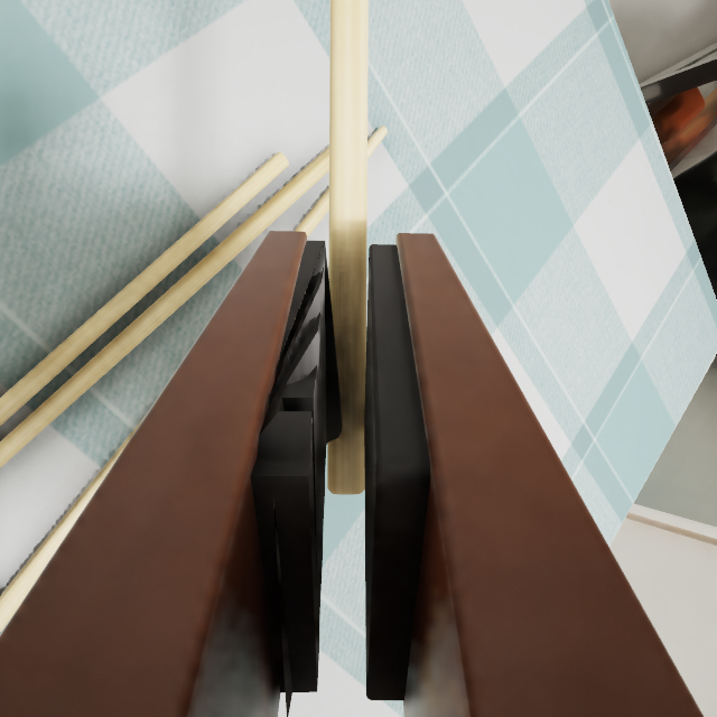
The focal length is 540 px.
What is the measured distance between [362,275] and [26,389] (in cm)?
10.7

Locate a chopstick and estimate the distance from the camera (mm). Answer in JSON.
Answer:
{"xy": [203, 231], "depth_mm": 158}

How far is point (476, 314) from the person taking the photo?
1.72 inches

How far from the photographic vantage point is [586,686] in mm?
20

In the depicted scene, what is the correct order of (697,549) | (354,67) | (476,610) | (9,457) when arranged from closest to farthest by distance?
(476,610), (354,67), (9,457), (697,549)

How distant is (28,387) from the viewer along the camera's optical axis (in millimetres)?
135

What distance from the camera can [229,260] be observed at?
163 millimetres

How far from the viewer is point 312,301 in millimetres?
46

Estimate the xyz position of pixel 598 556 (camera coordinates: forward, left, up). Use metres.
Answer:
(0.024, -0.011, -0.009)

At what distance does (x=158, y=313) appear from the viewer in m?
0.151

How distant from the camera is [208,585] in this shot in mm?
23

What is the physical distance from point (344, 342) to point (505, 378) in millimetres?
37

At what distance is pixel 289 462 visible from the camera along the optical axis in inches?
1.23

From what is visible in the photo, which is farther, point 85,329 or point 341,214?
point 85,329

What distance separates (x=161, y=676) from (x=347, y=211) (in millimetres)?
59

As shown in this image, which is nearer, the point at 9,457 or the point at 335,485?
the point at 335,485

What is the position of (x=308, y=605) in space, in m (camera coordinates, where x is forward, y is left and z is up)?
(0.037, 0.003, -0.017)
